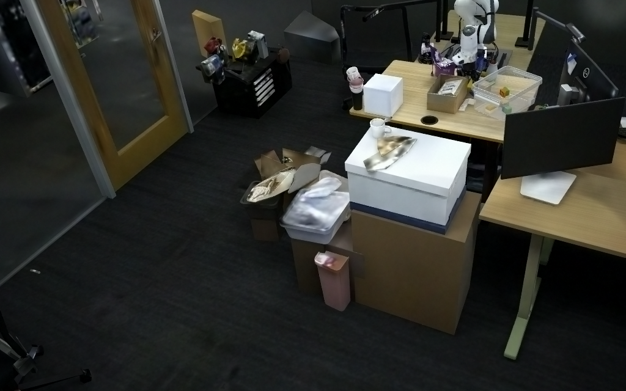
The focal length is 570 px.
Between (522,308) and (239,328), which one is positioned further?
(239,328)

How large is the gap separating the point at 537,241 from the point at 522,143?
1.543 feet

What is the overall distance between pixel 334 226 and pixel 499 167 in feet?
5.408

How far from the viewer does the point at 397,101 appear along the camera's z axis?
314.5 cm

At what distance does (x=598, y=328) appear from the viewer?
9.694 feet

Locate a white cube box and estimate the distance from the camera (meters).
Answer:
(382,104), 3.104 meters

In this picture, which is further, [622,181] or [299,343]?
[299,343]

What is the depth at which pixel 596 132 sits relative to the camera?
8.411 ft

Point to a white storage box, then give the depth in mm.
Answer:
[411, 211], 2646 mm

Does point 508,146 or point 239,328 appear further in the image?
point 239,328

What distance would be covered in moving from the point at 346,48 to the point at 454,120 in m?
1.631

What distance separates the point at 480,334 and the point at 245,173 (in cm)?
212.8

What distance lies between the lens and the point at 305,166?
11.635 feet

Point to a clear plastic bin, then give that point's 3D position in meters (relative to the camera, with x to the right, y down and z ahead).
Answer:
(488, 99), at (0.913, -0.500, 2.965)

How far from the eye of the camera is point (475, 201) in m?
2.781

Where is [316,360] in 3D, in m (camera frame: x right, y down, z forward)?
(0.018, 0.861, 2.972)

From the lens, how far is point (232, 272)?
352.7 cm

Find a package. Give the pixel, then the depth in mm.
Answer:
(452, 92), 3088 mm

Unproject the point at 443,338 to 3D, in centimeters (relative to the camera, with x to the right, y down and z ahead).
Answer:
(68.7, 75.1, 300.4)

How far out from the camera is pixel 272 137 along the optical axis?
4.688 m

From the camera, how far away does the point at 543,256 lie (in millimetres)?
3325

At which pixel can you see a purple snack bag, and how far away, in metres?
[445, 63], 3.322 metres

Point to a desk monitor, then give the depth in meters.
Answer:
(557, 134), 2.550 meters
